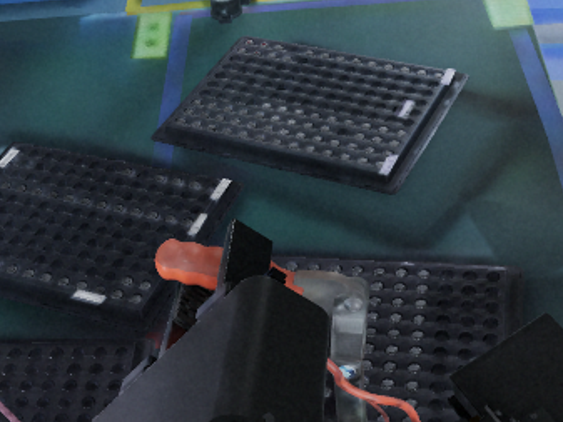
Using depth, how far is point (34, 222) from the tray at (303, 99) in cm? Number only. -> 32.3
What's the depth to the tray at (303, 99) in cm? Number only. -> 122.9
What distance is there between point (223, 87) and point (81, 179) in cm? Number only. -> 20.8
